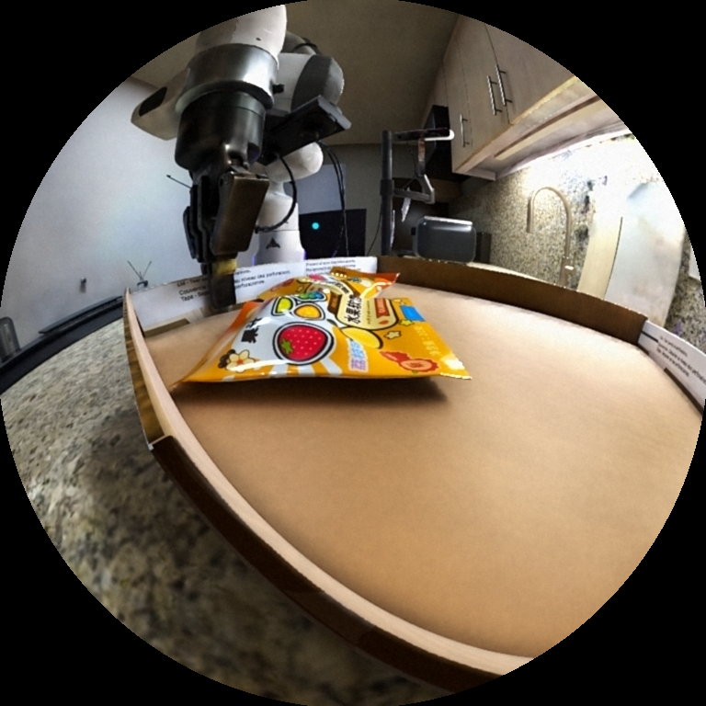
1. Which has the lower depth value, the kitchen appliance at 454,245 or the rectangular panel at 620,279?
The rectangular panel.
2. how far the rectangular panel at 620,279 from the cabinet door at 488,119
80.1cm.
3. Tell me how far into the scene the surface at 504,222 sits, measured from the camera.
112.2cm.
4. Distance from the surface at 541,508 to the kitchen appliance at 454,245?
114.8cm.
5. What is the depth value of the cabinet door at 488,119?
56.3cm.
